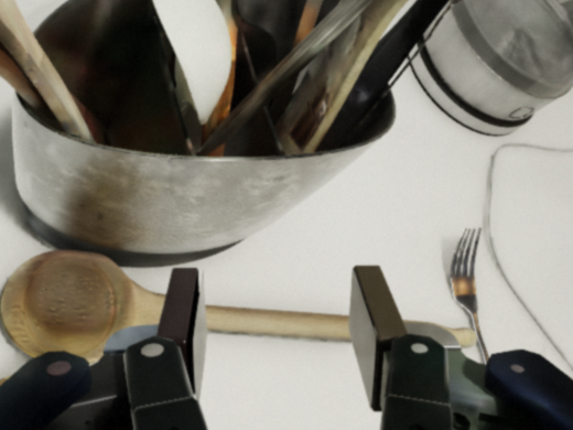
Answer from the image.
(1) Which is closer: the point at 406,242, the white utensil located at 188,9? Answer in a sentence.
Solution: The white utensil located at 188,9 is closer.
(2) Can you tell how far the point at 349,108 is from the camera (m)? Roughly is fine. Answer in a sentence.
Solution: I'd say 0.36 meters.
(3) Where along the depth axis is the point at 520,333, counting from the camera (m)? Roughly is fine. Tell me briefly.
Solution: Maybe 0.52 meters.
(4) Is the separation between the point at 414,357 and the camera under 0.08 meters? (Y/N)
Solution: N
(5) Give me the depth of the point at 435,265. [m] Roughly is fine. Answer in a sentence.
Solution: The camera is 0.51 meters from the point at 435,265.
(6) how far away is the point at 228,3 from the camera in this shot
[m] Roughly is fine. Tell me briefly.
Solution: Somewhere near 0.31 meters.
